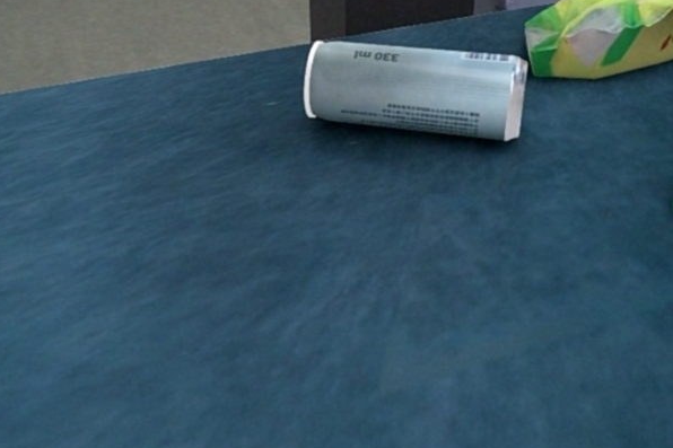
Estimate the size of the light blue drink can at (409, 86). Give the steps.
True size ~ 14.1 cm
Edge pixels: (304, 74), (523, 99)
Size in the image = sqrt((523 - 304)**2 + (99 - 74)**2) = 220 px
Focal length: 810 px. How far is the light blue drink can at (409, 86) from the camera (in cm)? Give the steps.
Distance from the camera = focal length * true size / size in the image = 810 * 14.1 / 220 = 51.9 cm
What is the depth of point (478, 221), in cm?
46.8
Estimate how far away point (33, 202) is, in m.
0.517
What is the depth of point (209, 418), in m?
0.367
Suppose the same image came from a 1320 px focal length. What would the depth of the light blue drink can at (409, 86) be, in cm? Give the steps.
Distance from the camera = focal length * true size / size in the image = 1320 * 14.1 / 220 = 84.6 cm
